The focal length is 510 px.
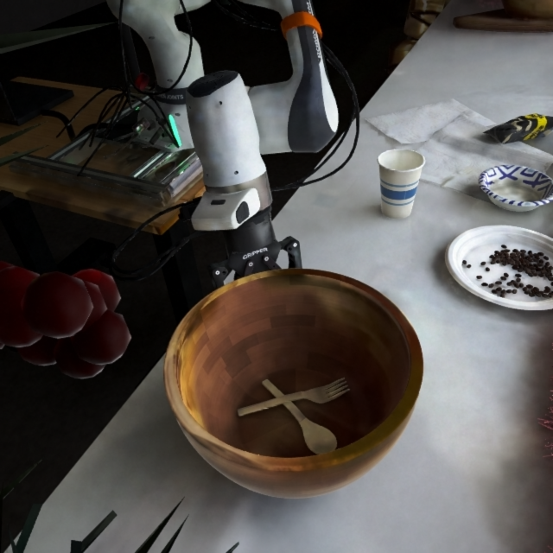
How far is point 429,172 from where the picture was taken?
1157mm

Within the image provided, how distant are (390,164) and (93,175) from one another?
66.1 cm

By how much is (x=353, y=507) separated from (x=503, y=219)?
66.2cm

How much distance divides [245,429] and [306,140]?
0.393 m

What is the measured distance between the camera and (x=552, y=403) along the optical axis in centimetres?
68.7

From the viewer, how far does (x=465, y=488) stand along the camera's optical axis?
1.997 feet

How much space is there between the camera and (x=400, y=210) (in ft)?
3.334

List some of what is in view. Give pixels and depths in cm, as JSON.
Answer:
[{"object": "white plate", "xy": [480, 241], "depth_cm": 94.6}, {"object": "white patterned paper cup", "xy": [396, 203], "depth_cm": 100.5}, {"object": "white paper towel", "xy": [412, 131], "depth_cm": 131.5}, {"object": "large wooden bowl", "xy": [266, 309], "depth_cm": 72.4}, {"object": "cream fork", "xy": [312, 396], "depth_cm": 69.8}, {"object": "spoon", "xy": [315, 436], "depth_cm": 65.8}]

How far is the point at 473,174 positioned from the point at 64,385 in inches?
59.19

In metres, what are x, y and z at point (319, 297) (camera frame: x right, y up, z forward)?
(0.059, -0.029, 0.711)

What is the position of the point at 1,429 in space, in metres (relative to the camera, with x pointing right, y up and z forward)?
(-0.913, -0.506, 1.706)

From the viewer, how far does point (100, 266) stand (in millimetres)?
2334

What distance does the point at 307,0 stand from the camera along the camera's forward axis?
27.21 inches

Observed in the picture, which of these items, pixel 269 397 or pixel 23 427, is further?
pixel 23 427

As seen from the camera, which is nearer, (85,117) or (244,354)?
(244,354)

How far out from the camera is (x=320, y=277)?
0.690 m

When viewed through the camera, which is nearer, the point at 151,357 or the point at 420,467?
the point at 420,467

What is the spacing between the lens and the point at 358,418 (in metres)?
0.670
